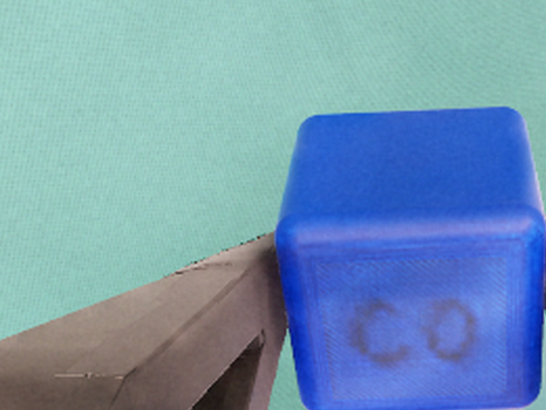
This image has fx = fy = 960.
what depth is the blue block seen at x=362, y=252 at roughly 5.5 in
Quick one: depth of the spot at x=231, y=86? roughly 12.8 in
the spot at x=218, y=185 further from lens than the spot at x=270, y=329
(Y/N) Y
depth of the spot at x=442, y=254 roughly 5.5 in
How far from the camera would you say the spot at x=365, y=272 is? roughly 5.6 in
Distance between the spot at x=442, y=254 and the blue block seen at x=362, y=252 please roughly 0.5 in
